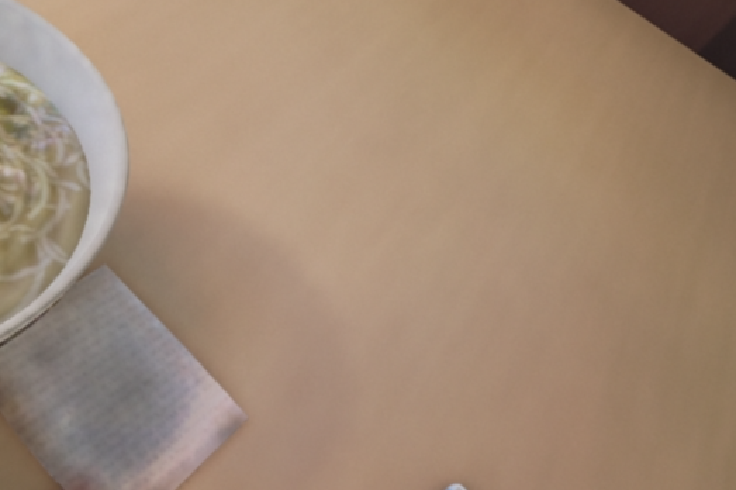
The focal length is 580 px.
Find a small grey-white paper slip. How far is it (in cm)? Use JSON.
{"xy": [102, 407], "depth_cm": 28.8}
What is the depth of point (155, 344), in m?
0.311
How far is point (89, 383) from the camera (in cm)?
29.1
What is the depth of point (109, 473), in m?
0.274
